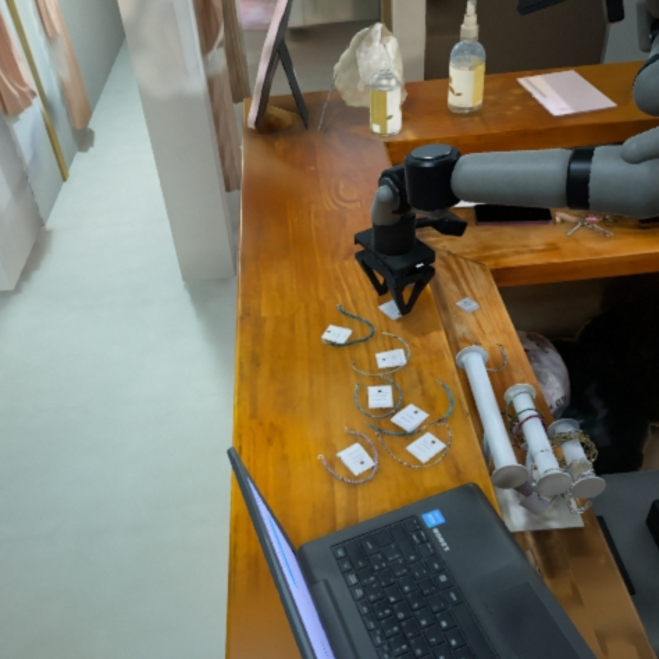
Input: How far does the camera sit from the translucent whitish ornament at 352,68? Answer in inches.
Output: 58.7 inches
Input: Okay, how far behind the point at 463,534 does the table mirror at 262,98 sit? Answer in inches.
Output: 27.5 inches
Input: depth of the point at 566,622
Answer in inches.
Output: 26.2 inches
